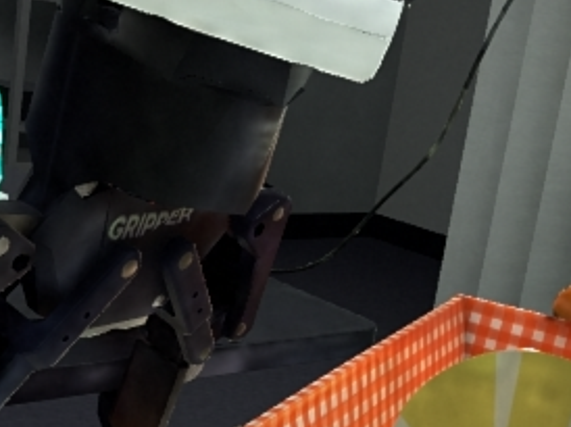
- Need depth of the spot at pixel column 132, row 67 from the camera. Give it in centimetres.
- 29.0 cm
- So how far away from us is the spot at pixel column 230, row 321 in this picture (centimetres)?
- 39.6 cm
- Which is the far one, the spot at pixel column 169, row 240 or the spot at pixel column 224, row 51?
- The spot at pixel column 169, row 240
